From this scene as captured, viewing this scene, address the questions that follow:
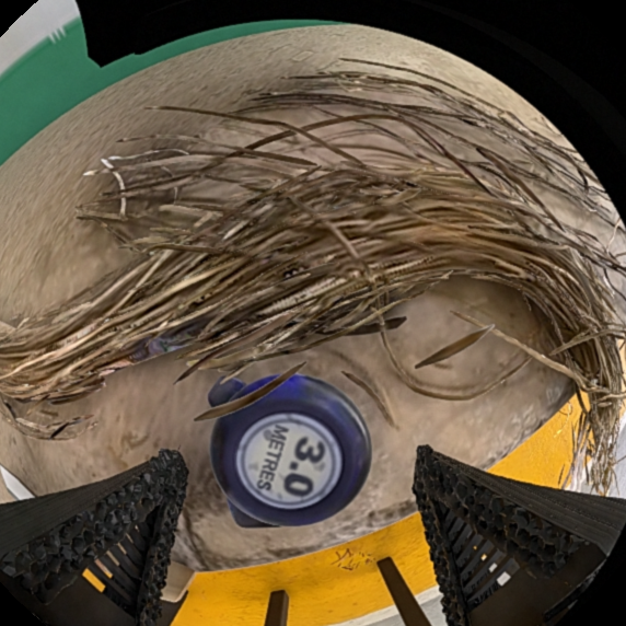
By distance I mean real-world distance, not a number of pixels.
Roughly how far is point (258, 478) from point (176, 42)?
37.0 cm

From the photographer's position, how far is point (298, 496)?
77 millimetres

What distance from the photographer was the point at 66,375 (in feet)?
0.293

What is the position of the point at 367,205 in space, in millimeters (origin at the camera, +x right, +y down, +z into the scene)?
(22, -43, 105)

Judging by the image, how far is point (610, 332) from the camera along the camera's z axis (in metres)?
0.090

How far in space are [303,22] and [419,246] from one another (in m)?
0.322

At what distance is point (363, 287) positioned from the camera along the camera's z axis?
113 mm

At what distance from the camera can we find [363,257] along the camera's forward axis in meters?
0.107

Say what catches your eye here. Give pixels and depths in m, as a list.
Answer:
- blue tape measure (303, 465): 0.079 m

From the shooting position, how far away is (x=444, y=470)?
0.069m

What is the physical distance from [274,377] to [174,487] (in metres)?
0.054

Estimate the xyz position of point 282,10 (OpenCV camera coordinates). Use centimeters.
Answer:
(-0.1, -1.7, 0.9)

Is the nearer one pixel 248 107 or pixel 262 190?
pixel 262 190

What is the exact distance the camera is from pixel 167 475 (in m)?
0.071

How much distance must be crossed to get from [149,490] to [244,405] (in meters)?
0.041

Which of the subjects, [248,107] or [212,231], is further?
[248,107]

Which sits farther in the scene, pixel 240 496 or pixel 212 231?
pixel 212 231

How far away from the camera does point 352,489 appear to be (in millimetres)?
80
